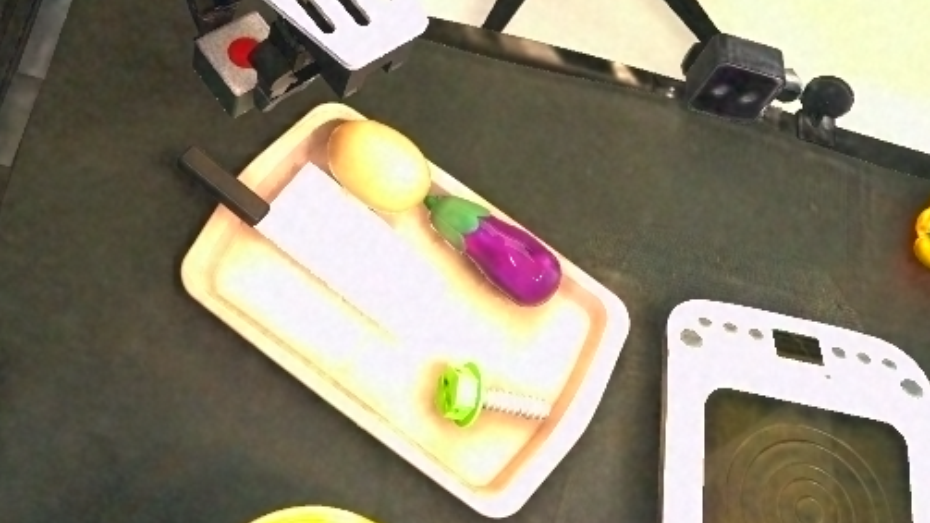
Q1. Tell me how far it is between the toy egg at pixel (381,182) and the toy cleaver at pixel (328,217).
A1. It comes to 3.8 centimeters.

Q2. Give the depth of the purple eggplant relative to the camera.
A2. About 61.4 centimeters.

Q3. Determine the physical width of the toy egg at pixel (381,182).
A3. Probably around 4.4 centimeters.

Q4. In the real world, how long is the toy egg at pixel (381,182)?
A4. Looks like 6.2 centimeters.

